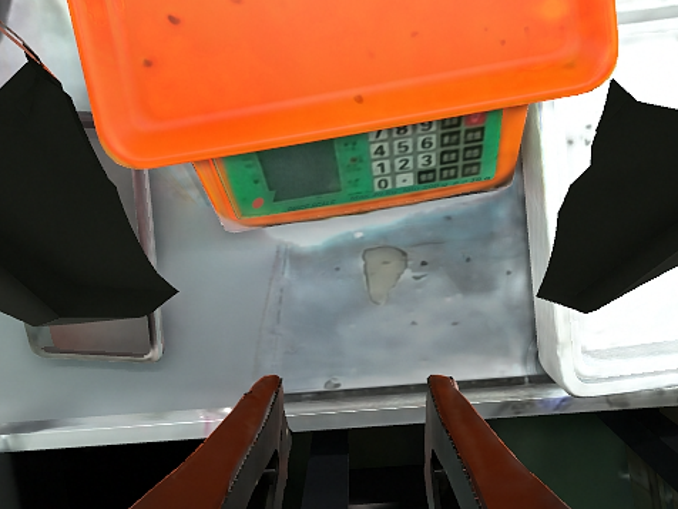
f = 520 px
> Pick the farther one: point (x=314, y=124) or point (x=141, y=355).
Given point (x=314, y=124) and point (x=141, y=355), the farther one from the lens is point (x=141, y=355).
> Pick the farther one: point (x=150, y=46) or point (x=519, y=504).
Given point (x=150, y=46) and point (x=519, y=504), the farther one from the lens is point (x=150, y=46).
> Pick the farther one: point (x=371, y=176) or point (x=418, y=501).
Given point (x=371, y=176) and point (x=418, y=501), the farther one from the lens is point (x=418, y=501).
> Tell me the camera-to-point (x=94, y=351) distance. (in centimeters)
The camera is separated from point (x=94, y=351) by 43.3 centimeters.
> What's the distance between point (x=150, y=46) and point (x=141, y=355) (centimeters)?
From point (x=150, y=46) to point (x=141, y=355) it is 23.8 centimeters.
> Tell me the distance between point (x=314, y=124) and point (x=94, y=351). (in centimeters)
The direct distance between point (x=314, y=124) and point (x=94, y=351) works out to 27.6 centimeters.
